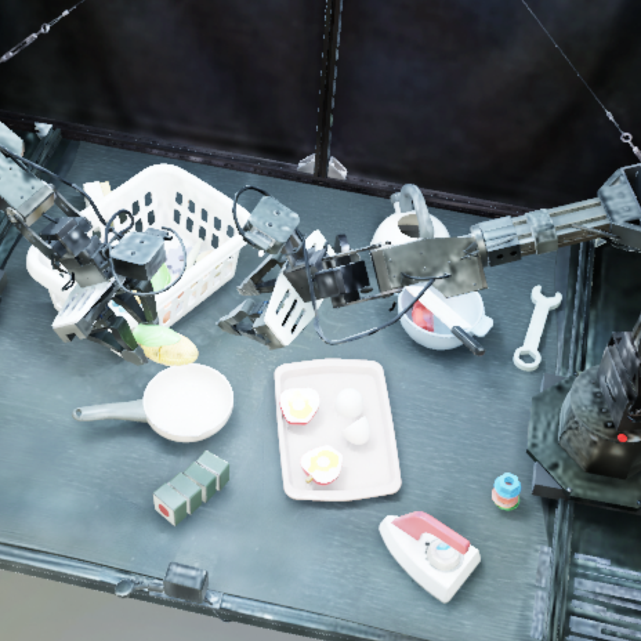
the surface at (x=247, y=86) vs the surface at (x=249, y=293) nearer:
The surface at (x=249, y=293).
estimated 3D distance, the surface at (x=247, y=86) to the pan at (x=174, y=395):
0.51 m.
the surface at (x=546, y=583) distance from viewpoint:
1.48 m.
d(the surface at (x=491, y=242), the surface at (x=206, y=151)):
0.80 m.
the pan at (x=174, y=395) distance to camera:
1.63 m.
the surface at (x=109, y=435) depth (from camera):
1.59 m.
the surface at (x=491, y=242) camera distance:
1.25 m.
